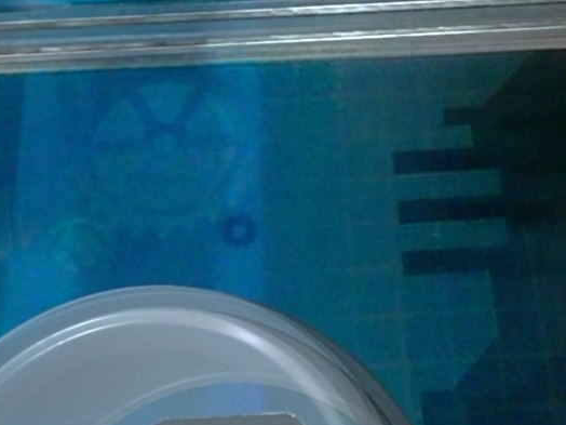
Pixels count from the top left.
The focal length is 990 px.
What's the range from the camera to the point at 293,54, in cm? Close to 83.2 centimetres.
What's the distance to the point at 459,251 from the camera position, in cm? Depth: 75.5 centimetres.
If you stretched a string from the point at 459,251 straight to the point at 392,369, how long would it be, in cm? It's about 10.6 centimetres.
